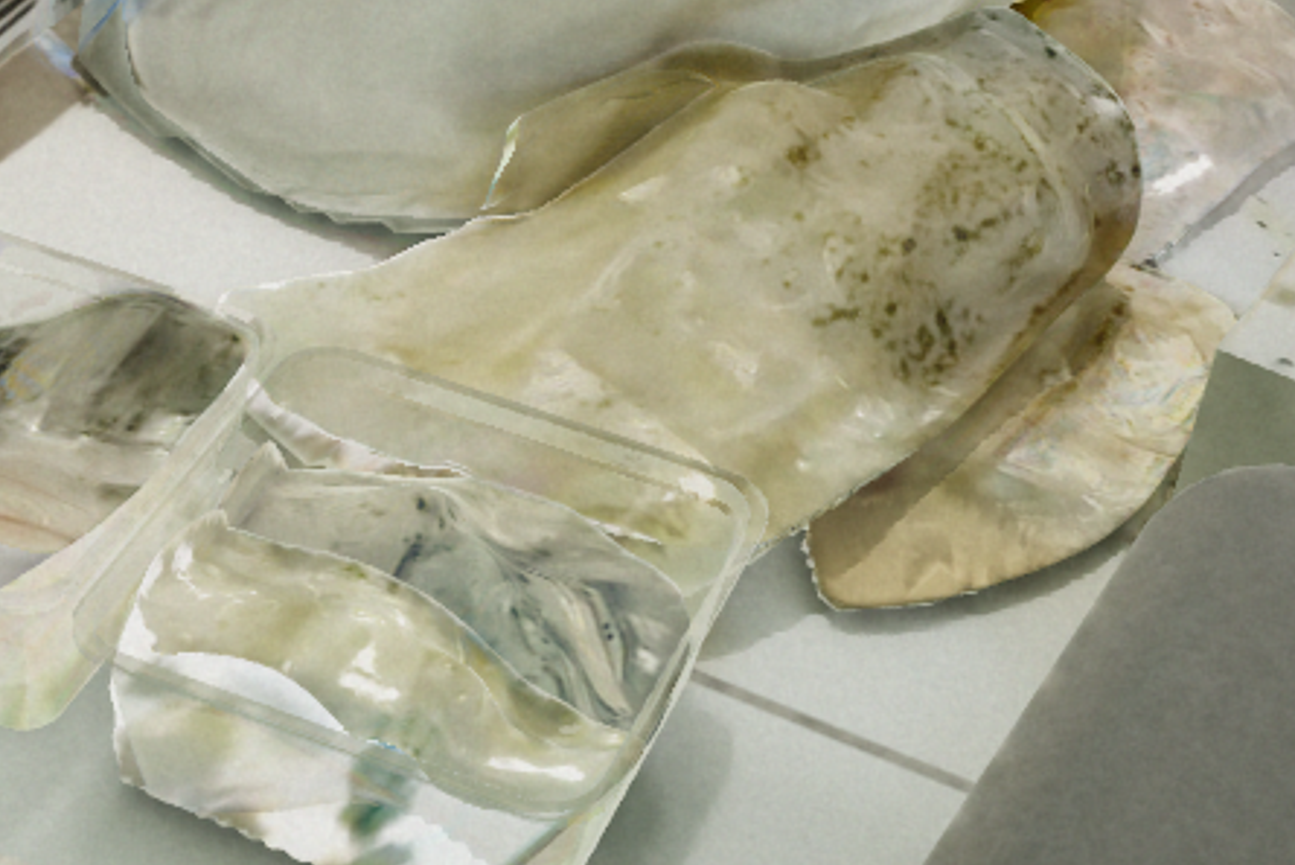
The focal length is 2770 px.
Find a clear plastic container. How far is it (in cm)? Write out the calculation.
Location: (257, 755)
Edges: (146, 523), (665, 718)
Size in the image = √((665 − 146)² + (718 − 523)²) = 554 px
True size ≈ 17.3 cm
Distance from the camera = focal length × true size ÷ size in the image = 2770 × 17.3 ÷ 554 = 86.5 cm
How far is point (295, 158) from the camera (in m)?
1.104
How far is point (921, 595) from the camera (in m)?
0.942
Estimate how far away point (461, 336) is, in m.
0.998
